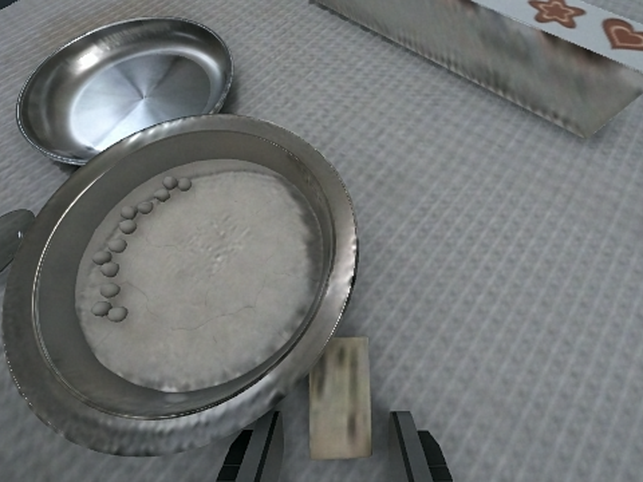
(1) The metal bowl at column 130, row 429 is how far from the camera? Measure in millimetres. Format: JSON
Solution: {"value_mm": 85}
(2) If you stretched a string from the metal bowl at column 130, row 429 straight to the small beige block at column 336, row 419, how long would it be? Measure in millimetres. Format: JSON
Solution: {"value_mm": 68}
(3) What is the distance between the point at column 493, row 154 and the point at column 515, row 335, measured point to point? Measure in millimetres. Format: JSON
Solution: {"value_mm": 110}
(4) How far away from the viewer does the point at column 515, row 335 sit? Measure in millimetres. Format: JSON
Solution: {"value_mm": 115}
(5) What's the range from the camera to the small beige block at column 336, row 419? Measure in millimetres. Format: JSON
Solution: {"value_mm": 96}
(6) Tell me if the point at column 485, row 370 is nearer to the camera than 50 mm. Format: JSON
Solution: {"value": false}
